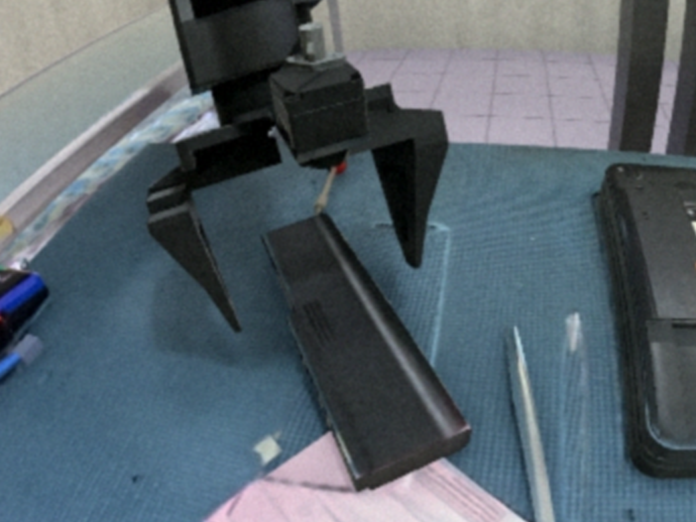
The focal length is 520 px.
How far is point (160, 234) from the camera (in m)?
0.21
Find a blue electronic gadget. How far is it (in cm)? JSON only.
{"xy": [11, 293], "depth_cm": 31.6}
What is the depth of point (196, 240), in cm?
21.8
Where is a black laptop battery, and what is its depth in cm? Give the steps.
Position in the image: (327, 303)
Edges: (305, 367), (404, 324)
Apparent span = √((404 - 305)² + (367 - 324)²) = 108 px
Real span ≈ 5.9 cm
Depth = focal length × real span / apparent span = 520 × 5.9 / 108 = 28.4 cm
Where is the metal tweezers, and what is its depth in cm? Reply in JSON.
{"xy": [537, 482], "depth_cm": 20.9}
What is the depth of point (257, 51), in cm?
20.4
